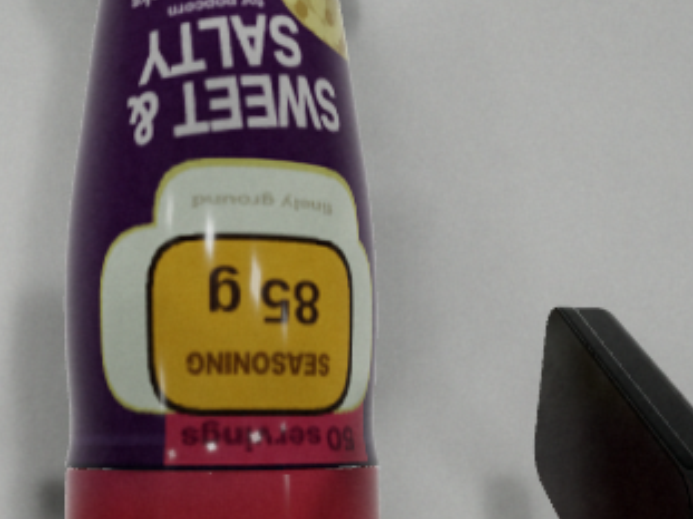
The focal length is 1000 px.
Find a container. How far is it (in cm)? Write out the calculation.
Pixel: (206, 279)
Edge pixels: (71, 194), (369, 194)
Size in the image = 369 - 71 = 298 px
True size: about 4.5 cm
Depth = focal length * true size / size in the image = 1000 * 4.5 / 298 = 15.1 cm
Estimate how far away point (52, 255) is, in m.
0.19
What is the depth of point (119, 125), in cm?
14.8
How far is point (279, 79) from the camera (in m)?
0.15
